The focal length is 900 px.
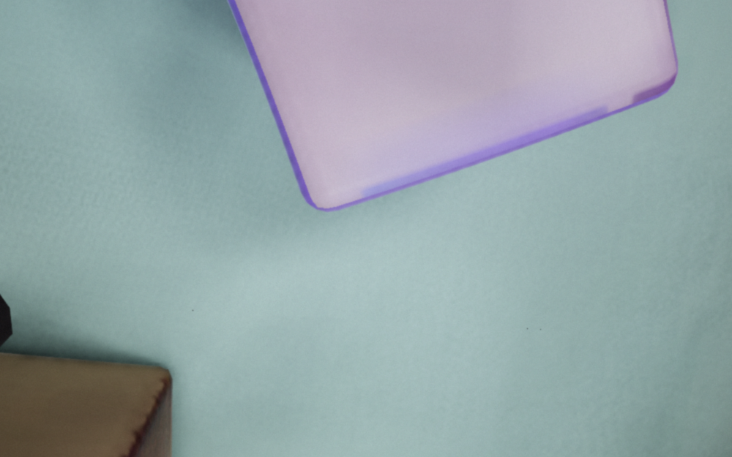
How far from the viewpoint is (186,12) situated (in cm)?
26.5

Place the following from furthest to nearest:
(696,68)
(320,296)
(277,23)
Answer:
(320,296)
(696,68)
(277,23)

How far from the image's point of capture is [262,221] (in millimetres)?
286

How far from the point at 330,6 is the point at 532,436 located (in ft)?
0.687

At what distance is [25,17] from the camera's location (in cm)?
26.6

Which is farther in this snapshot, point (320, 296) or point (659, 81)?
point (320, 296)

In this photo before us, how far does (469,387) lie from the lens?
304 mm

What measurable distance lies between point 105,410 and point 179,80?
101 millimetres

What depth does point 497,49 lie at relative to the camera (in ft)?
0.471

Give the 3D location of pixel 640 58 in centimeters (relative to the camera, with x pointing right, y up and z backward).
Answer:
(4.4, 2.7, -14.4)

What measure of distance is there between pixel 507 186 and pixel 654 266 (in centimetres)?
5.5

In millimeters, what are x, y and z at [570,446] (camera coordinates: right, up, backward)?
(71, -75, -312)

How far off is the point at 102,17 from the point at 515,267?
0.148 metres

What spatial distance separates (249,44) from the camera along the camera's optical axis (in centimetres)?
14.5

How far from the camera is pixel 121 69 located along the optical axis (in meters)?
0.271

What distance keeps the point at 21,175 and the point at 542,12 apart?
0.194m

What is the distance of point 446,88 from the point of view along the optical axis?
14.6cm

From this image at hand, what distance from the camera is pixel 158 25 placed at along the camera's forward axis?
26.7 cm

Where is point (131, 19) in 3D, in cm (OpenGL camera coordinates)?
(-6.9, 6.2, -26.6)

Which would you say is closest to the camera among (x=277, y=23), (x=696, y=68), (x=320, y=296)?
(x=277, y=23)

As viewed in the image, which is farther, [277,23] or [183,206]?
[183,206]

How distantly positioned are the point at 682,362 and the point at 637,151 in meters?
0.075

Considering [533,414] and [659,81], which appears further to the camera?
[533,414]
